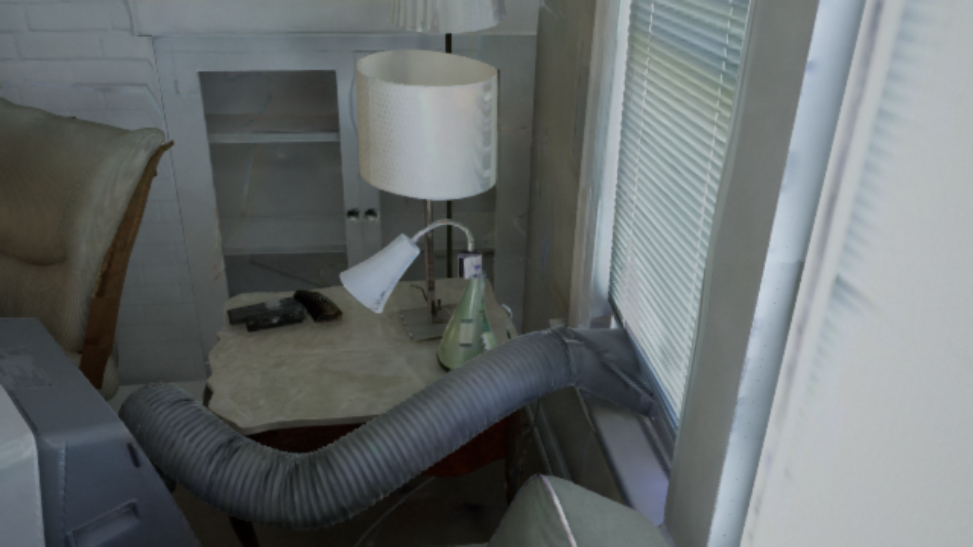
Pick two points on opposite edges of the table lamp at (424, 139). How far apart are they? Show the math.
Actual span: about 28.2 cm
Edge pixels: (358, 139), (497, 139)
Span in pixels = 497 - 358 = 139 px
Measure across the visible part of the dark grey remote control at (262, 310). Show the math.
Actual span: about 17.2 cm
Edge pixels: (228, 318), (300, 303)
Span in pixels = sqrt((300 - 228)^2 + (318 - 303)^2) = 74 px
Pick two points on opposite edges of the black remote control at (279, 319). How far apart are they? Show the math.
Actual span: about 13.6 cm
Edge pixels: (246, 326), (305, 315)
Span in pixels = sqrt((305 - 246)^2 + (326 - 315)^2) = 60 px
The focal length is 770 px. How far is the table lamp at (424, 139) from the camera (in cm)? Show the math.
Distance from the camera = focal length * actual span / span in pixels = 770 * 28.2 / 139 = 156.2 cm
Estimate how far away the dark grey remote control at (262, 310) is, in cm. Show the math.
Distance from the camera = focal length * actual span / span in pixels = 770 * 17.2 / 74 = 179.0 cm
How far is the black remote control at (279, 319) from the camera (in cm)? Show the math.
Distance from the camera = focal length * actual span / span in pixels = 770 * 13.6 / 60 = 174.5 cm
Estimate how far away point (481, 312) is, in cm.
164.6
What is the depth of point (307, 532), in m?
2.036
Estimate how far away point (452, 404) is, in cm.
141.4
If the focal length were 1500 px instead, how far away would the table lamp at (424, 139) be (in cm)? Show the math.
Distance from the camera = focal length * actual span / span in pixels = 1500 * 28.2 / 139 = 304.3 cm
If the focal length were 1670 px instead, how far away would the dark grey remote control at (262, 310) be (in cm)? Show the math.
Distance from the camera = focal length * actual span / span in pixels = 1670 * 17.2 / 74 = 388.2 cm
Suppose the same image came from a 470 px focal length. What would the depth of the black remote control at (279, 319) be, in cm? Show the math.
Distance from the camera = focal length * actual span / span in pixels = 470 * 13.6 / 60 = 106.5 cm
